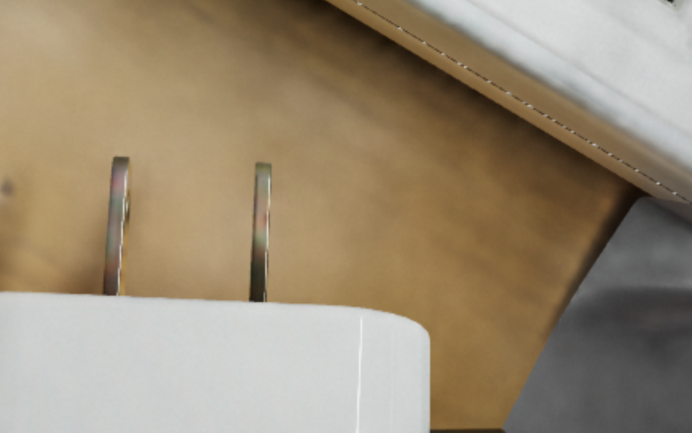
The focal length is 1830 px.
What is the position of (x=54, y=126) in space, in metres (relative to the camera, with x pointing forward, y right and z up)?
(0.192, -0.031, 0.009)

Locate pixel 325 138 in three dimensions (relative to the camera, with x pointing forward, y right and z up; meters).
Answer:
(0.204, -0.002, 0.009)

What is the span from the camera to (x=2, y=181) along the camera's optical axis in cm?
19.1

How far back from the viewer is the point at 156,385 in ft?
0.475

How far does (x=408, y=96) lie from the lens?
0.679 ft

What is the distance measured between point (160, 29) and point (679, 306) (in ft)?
0.229

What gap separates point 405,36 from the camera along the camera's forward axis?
0.194 m

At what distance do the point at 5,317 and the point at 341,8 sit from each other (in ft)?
0.219

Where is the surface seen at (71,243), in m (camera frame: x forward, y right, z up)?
(0.195, -0.029, -0.003)

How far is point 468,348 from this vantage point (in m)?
0.213

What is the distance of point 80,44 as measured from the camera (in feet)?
0.631

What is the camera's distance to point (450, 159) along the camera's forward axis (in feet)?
0.688

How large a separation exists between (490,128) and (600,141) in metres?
0.018

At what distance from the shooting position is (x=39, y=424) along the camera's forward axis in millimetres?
143

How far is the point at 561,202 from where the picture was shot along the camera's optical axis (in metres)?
0.215
